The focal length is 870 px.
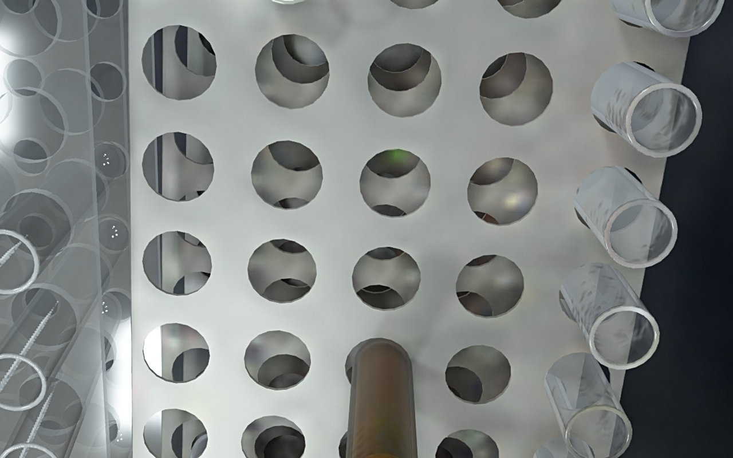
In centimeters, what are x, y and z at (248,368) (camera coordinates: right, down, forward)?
(-2.7, 3.2, 19.8)

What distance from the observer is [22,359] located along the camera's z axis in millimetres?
151

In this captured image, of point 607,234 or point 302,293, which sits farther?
point 302,293

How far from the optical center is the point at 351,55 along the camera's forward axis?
14.9 centimetres

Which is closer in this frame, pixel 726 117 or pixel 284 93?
pixel 284 93

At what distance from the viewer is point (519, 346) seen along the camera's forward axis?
16.7cm

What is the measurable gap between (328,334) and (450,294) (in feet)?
0.080

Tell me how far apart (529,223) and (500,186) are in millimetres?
27

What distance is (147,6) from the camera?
0.147m

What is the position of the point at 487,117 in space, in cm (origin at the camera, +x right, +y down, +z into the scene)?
(2.1, -1.9, 15.2)

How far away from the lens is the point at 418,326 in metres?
0.165

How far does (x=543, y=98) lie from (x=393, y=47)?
43 mm

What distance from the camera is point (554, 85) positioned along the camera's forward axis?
0.151 metres

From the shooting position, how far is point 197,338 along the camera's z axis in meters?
0.195

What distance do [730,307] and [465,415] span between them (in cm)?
9.8

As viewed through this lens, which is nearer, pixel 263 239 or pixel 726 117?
pixel 263 239

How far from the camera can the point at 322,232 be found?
159mm

